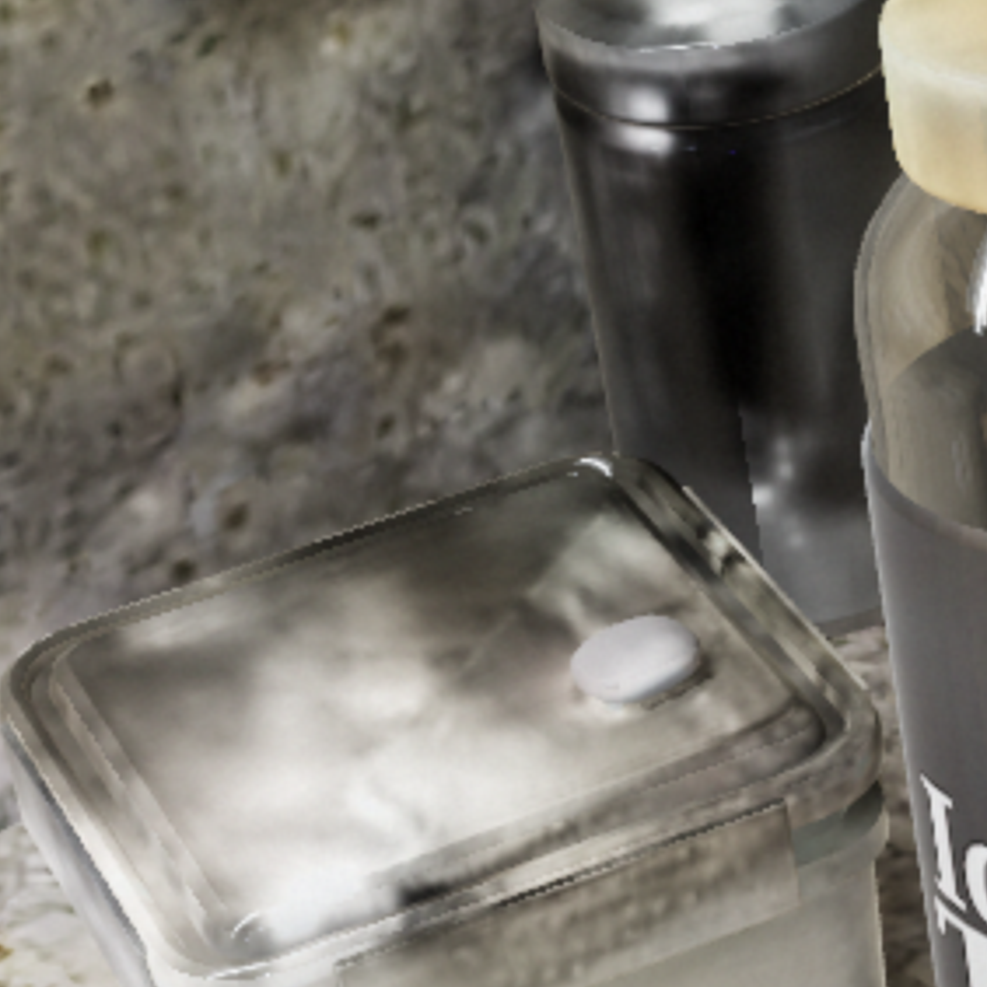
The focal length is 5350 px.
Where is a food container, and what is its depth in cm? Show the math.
Pixel: (425, 754)
Edges: (119, 985), (881, 723)
Size in the image = sqrt((881 - 119)^2 + (985 - 723)^2) = 806 px
Real size: about 12.5 cm
Depth = focal length * real size / size in the image = 5350 * 12.5 / 806 = 83.0 cm
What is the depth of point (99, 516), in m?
0.969
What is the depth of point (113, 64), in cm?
93.7
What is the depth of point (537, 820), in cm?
83.3
